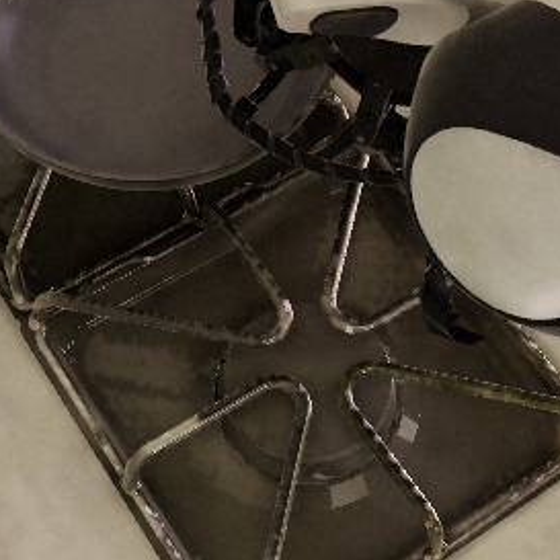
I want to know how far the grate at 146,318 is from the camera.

approximately 63.0 cm

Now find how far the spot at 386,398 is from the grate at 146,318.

approximately 12.8 cm

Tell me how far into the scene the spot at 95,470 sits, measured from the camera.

approximately 63.0 cm

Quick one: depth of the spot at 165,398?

approximately 67.1 cm

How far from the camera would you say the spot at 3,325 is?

approximately 66.4 cm

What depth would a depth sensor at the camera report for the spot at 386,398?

approximately 63.9 cm

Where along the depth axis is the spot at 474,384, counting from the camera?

approximately 61.6 cm

